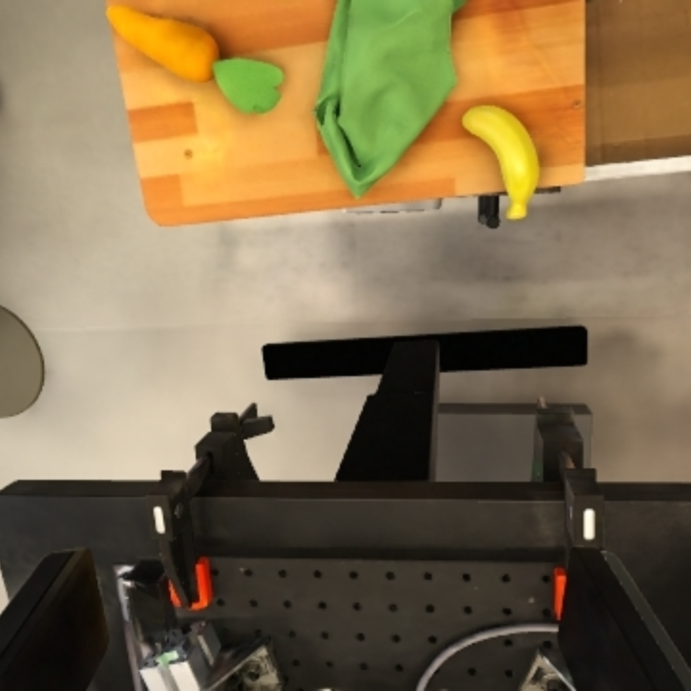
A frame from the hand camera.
What is the projected distance from the fingertips to the green cloth towel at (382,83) along the approach direction?
[A] 69 cm
[B] 22 cm
[C] 13 cm
[D] 39 cm
Answer: [D]
How far should the fingers shift up or down, in the wrist frame, to be in line with the green cloth towel?
[A] down 13 cm
[B] up 13 cm
Answer: [B]
Is the TCP nearer the grey cable or the yellow banana?
[A] the grey cable
[B] the yellow banana
Answer: [A]
